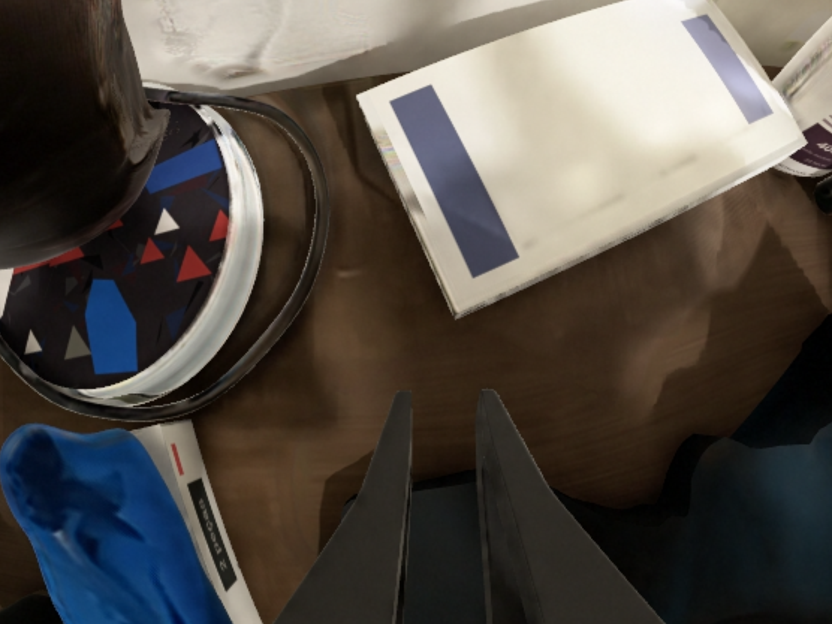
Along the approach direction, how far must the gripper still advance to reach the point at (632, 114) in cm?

10.9 cm.

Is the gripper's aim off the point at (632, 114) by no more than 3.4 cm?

Nope.

